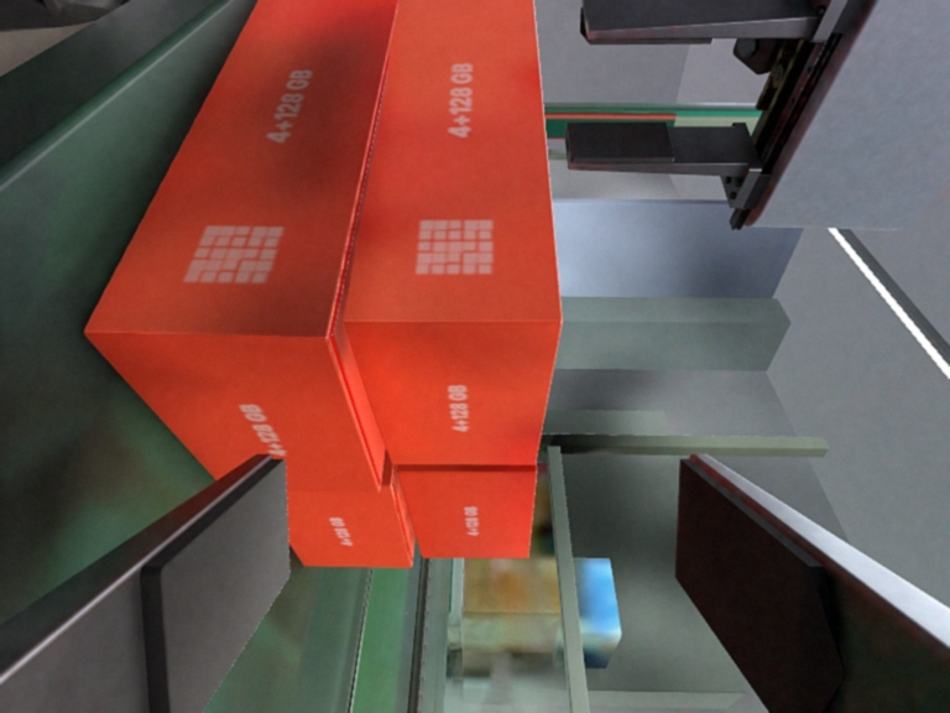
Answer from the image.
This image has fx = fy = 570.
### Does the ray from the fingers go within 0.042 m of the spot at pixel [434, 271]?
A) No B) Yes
A

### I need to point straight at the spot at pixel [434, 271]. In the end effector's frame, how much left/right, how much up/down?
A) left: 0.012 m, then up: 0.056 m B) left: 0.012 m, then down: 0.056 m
A

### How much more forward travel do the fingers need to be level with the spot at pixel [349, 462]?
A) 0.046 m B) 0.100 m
A

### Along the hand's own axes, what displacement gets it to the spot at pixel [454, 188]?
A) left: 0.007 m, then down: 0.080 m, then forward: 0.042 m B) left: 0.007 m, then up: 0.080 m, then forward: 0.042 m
B

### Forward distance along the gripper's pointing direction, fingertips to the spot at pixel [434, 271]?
0.022 m

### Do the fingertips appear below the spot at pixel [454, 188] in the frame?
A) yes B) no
A

